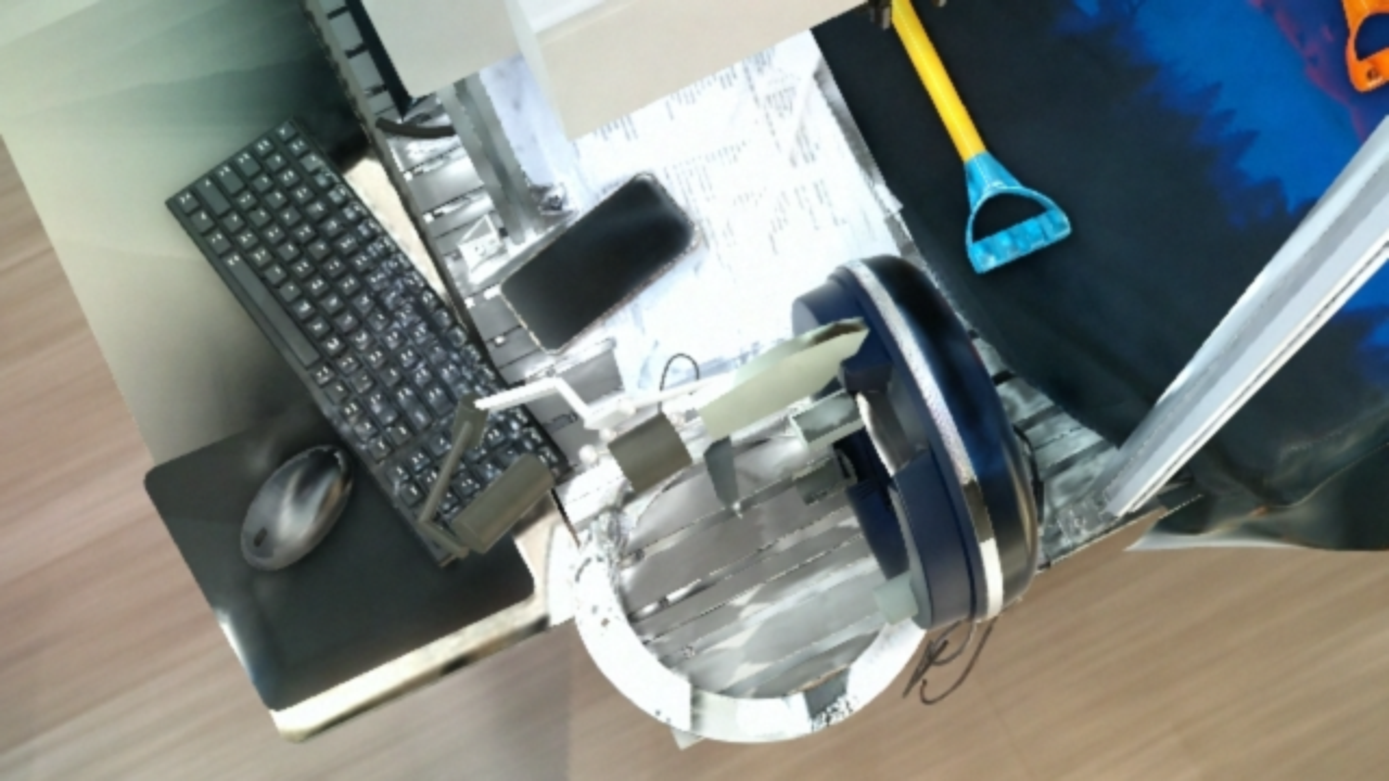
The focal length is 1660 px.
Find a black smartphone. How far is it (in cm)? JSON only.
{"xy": [597, 272], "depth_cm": 127.6}
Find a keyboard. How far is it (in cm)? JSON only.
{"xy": [404, 339], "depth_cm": 128.0}
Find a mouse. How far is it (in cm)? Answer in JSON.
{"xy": [315, 502], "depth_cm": 123.8}
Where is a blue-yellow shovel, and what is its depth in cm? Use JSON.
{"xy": [964, 135], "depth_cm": 128.5}
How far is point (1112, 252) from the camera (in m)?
1.28
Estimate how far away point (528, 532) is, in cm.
125.9
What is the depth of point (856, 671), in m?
1.20
